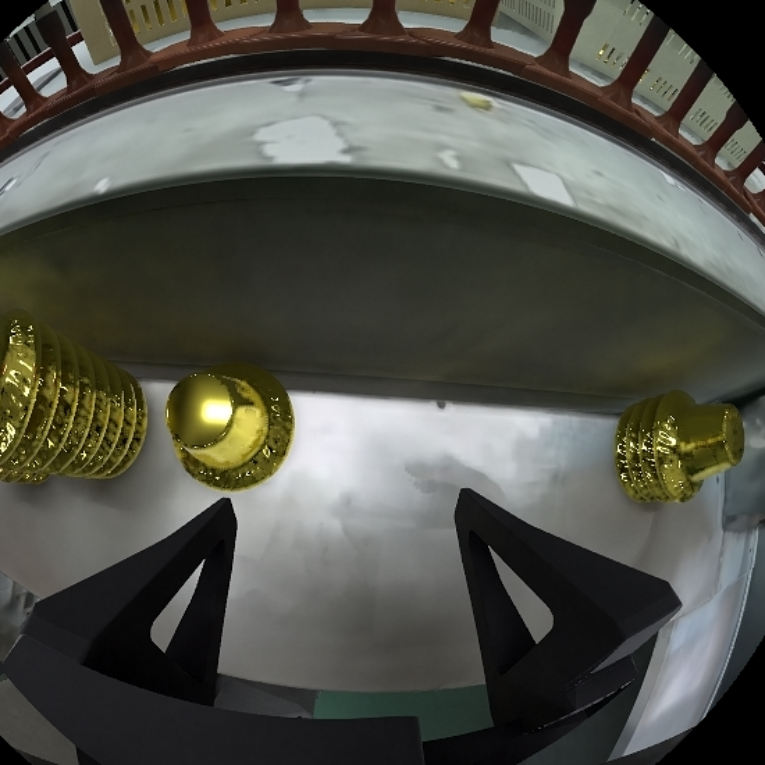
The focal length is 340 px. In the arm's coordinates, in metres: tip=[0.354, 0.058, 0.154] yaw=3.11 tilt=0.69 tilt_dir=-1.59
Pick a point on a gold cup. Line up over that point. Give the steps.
Gold cup: at (244, 411)
Spot straight below the gripper: (344, 491)
Offset right in the image ≈ -0.063 m
Offset up in the image ≈ 0.052 m
Image right, in the arm's axes = (cos(yaw), sin(yaw)) = (cos(3.11), sin(3.11)) = (-1.000, 0.032)
Image up, in the arm's axes = (-sin(yaw), cos(yaw)) = (-0.032, -1.000)
Move = offset right * image right + offset up * image up = -0.063 * (-1.000, 0.032) + 0.052 * (-0.032, -1.000) = (0.061, -0.054) m
Goal = tip + move = (0.354, 0.058) + (0.061, -0.054) = (0.415, 0.004) m
Distance to move = sqrt(0.061^2 + (-0.054)^2) = 0.081 m
Lined up before moving (within 0.02 m)? 0.081 >= 0.02, so no
